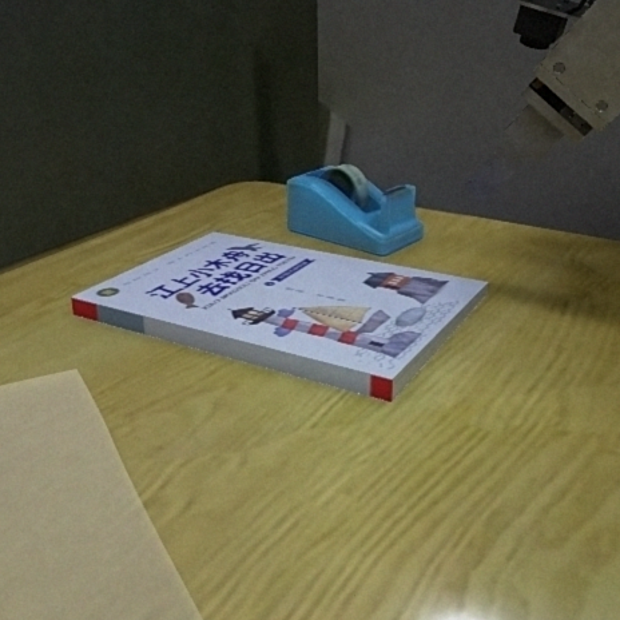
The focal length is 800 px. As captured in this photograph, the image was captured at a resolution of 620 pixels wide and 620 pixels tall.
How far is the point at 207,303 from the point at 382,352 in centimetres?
11.6

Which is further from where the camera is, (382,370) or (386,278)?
(386,278)

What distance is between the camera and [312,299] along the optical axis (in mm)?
474

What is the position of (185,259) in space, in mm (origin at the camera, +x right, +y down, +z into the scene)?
(-84, -34, 539)

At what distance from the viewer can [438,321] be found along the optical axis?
0.445 metres

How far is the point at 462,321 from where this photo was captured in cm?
46.8

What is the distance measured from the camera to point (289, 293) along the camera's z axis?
0.484 m

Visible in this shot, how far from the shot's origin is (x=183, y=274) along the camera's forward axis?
51.3 centimetres

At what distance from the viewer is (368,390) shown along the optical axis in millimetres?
394

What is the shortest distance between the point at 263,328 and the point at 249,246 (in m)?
0.138

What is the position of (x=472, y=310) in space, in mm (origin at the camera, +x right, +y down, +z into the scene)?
(97, 0, 481)

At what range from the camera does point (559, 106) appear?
1.307ft

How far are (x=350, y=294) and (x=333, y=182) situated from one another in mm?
140

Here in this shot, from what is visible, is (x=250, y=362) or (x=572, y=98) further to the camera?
(x=250, y=362)

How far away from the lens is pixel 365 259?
53.8 centimetres

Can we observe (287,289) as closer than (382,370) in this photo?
No

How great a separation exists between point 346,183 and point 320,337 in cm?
19.2
